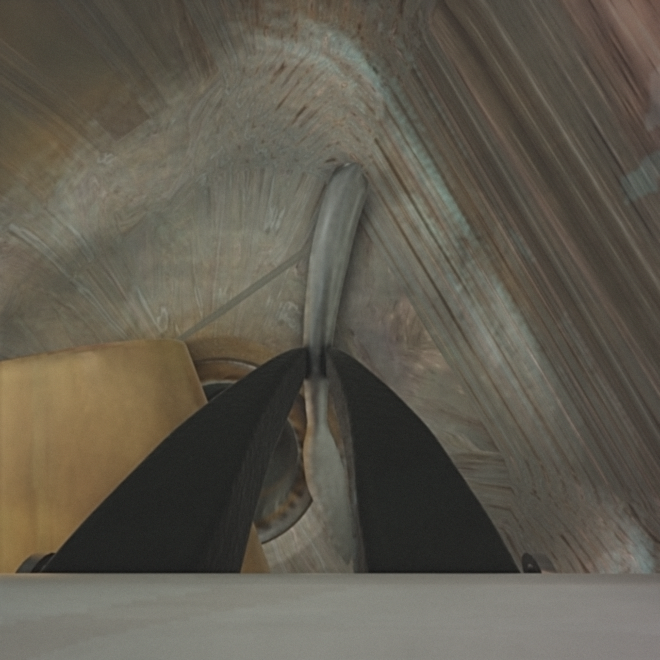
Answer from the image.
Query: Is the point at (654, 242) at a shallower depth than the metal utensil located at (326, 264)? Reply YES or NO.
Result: YES
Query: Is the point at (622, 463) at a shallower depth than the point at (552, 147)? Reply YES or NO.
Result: NO
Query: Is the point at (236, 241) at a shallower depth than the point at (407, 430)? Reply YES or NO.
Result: NO
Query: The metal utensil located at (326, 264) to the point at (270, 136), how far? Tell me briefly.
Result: Close to 77mm.
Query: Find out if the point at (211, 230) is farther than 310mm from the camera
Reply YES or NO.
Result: NO
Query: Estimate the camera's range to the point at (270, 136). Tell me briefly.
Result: Around 147mm.
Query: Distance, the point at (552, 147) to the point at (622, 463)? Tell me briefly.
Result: Around 143mm, point to point.
